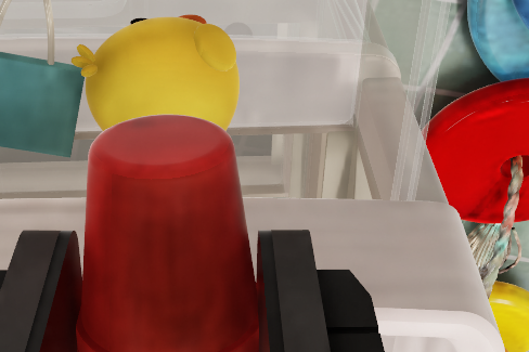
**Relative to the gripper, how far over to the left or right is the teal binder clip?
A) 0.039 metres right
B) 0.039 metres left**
B

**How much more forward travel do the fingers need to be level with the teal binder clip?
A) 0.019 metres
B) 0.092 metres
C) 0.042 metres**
B

